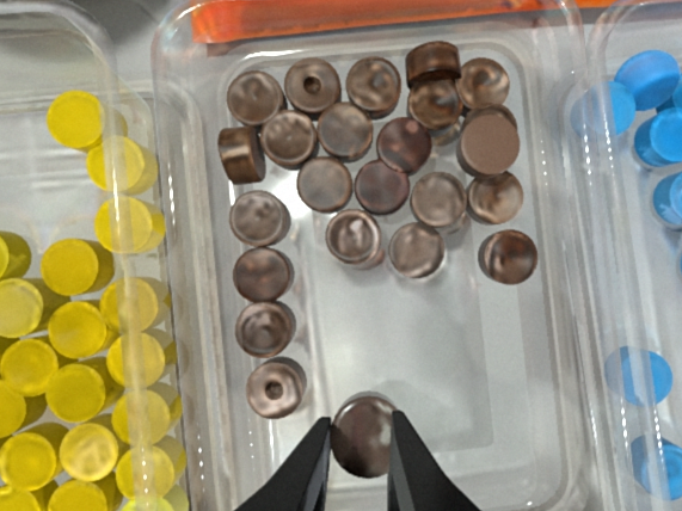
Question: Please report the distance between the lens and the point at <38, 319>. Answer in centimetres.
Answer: 13.9 centimetres

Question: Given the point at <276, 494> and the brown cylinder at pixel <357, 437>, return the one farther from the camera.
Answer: the brown cylinder at pixel <357, 437>

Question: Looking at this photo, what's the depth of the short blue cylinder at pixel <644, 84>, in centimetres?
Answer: 12.0 centimetres

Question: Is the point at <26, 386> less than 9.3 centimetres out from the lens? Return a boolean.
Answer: false

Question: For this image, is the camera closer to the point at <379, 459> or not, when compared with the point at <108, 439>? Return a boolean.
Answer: true

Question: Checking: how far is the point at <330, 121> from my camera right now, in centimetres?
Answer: 13.3 centimetres

